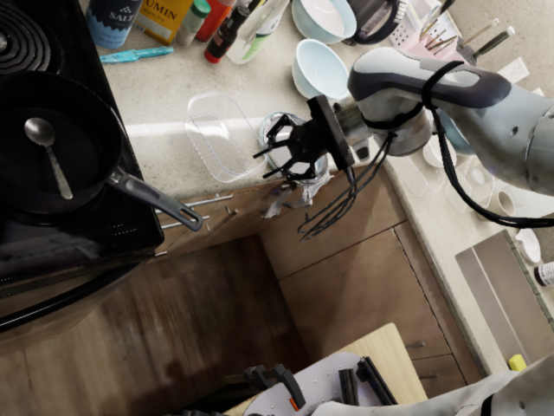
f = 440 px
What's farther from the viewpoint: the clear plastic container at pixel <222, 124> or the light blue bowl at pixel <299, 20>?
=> The light blue bowl.
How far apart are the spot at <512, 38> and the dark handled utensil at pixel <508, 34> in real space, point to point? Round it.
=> 1 ft.
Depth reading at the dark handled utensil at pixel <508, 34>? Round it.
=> 4 ft.
